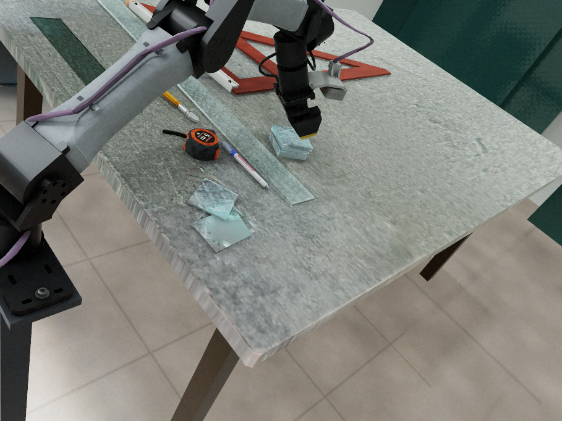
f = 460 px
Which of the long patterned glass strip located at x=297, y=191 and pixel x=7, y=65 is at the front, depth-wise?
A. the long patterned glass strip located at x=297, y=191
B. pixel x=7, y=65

A.

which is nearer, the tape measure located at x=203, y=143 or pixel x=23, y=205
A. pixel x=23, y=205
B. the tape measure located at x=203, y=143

A.

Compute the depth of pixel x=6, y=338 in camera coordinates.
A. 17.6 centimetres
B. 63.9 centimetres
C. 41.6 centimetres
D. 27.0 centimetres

B.

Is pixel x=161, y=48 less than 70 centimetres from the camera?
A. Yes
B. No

A.

